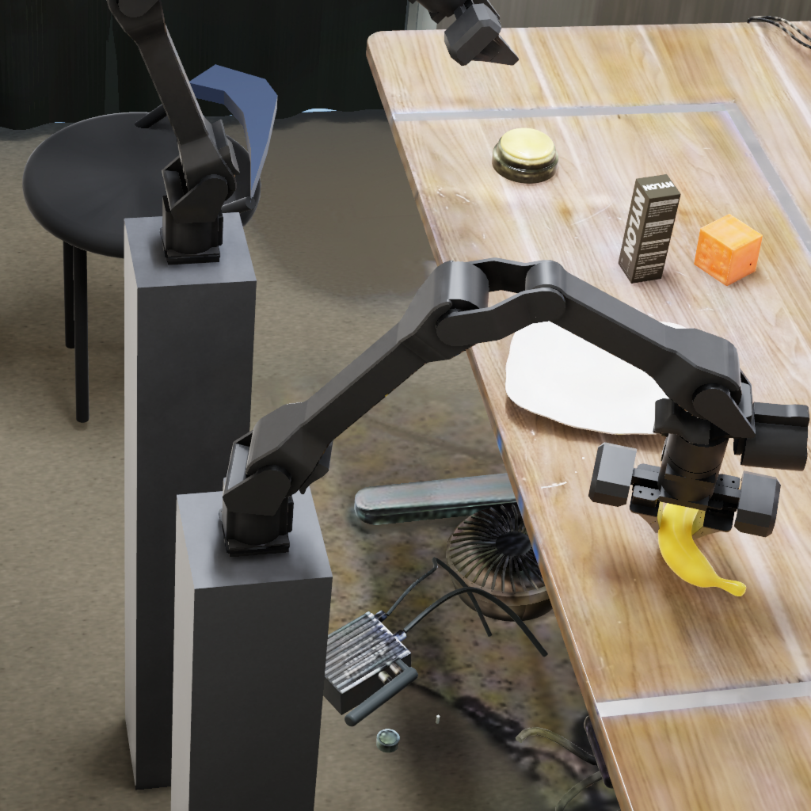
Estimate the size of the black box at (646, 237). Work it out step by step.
Actual size ≈ 13.6 cm
Edges: (637, 282), (661, 174)
Apparent size = √((661 - 637)² + (282 - 174)²) = 111 px
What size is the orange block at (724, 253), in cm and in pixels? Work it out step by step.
Actual size ≈ 7.4 cm
Edges: (710, 275), (744, 224)
Apparent size = √((744 - 710)² + (275 - 224)²) = 61 px
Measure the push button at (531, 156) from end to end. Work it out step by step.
Actual size ≈ 8.5 cm
Edges: (492, 156), (558, 156)
Apparent size = 558 - 492 = 66 px
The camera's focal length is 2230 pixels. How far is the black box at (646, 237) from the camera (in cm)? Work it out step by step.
Distance = focal length · actual size / apparent size = 2230 · 13.6 / 111 = 273.2 cm
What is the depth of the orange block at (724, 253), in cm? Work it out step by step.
Distance = focal length · actual size / apparent size = 2230 · 7.4 / 61 = 270.5 cm
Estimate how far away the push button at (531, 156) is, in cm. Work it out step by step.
Distance = focal length · actual size / apparent size = 2230 · 8.5 / 66 = 287.2 cm
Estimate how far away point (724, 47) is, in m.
3.116
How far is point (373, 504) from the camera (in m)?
3.570
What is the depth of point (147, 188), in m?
3.524
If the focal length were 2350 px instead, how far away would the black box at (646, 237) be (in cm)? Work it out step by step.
Distance = focal length · actual size / apparent size = 2350 · 13.6 / 111 = 287.9 cm
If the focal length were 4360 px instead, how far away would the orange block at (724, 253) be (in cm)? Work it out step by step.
Distance = focal length · actual size / apparent size = 4360 · 7.4 / 61 = 528.9 cm
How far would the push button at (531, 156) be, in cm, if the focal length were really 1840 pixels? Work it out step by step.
Distance = focal length · actual size / apparent size = 1840 · 8.5 / 66 = 237.0 cm
